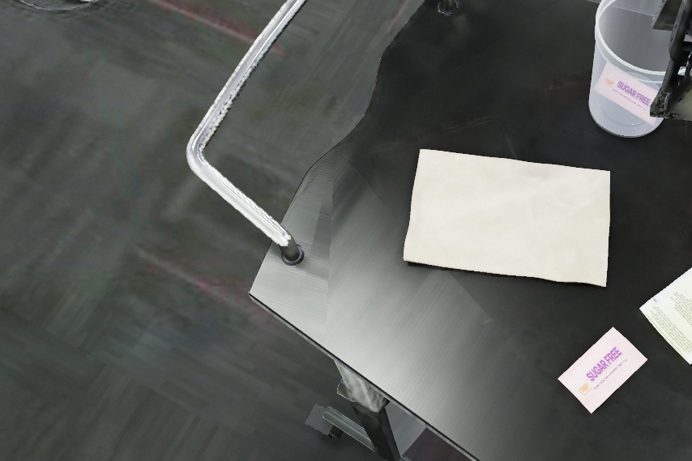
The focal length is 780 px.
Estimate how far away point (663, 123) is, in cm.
68.0
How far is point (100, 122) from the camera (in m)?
1.903
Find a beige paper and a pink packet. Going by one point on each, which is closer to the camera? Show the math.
Beige paper: at (469, 194), depth ≈ 66.0 cm
Pink packet: at (598, 370), depth ≈ 59.2 cm
Comparison: 59.2 < 66.0
Closer to the camera: pink packet
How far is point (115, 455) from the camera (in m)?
1.562
